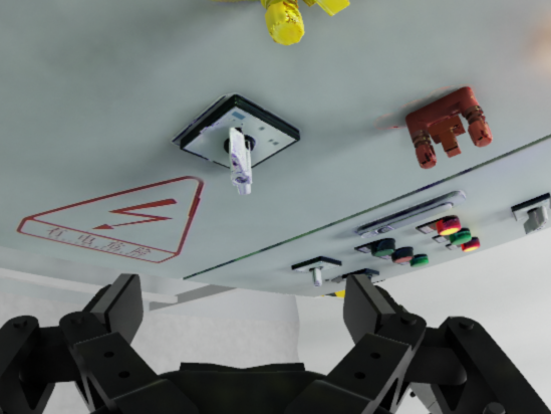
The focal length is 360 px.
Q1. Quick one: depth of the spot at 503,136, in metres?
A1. 0.224 metres

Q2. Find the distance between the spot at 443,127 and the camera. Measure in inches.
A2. 7.1 inches

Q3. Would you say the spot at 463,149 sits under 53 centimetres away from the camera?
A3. yes

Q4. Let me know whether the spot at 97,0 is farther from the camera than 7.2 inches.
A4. no

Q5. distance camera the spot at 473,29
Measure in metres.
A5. 0.139 metres

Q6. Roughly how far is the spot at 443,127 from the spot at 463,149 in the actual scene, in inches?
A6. 2.9 inches

